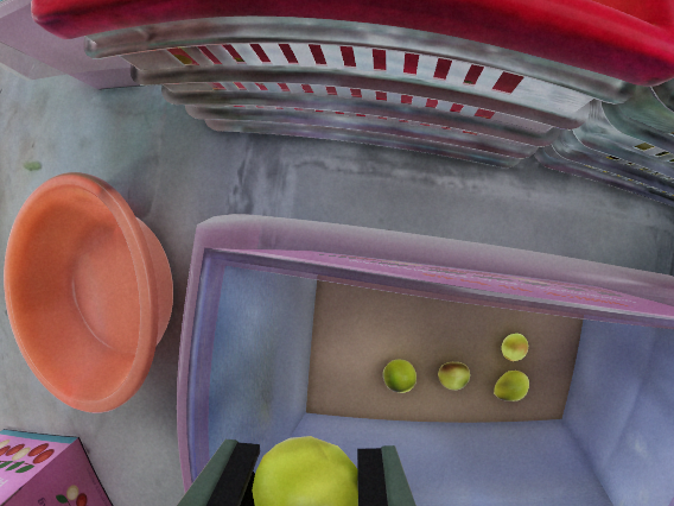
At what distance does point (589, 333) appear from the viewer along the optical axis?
0.346 metres

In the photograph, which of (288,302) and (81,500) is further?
(81,500)

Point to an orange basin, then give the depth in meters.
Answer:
[74, 242], 0.443 meters

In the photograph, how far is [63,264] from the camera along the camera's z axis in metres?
0.439

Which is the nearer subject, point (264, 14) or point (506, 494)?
point (264, 14)

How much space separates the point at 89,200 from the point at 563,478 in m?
0.607

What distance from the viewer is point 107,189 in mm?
325

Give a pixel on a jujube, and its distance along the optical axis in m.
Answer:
[313, 497], 0.083 m

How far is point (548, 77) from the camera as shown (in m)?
0.162

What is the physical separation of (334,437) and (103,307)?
365 millimetres

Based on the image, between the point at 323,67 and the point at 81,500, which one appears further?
the point at 81,500

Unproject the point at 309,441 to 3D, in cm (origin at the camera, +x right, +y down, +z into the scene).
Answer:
(-0.9, 5.7, 10.1)

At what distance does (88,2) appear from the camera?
0.135m

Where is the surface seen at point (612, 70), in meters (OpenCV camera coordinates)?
(0.128, -0.088, 0.123)

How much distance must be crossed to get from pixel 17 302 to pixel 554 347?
2.293 ft

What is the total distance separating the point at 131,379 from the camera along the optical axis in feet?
1.071

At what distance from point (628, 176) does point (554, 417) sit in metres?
0.303

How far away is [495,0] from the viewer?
11.2 cm

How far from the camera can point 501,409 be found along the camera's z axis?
381mm

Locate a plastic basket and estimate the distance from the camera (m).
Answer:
[332,40], 0.177 m
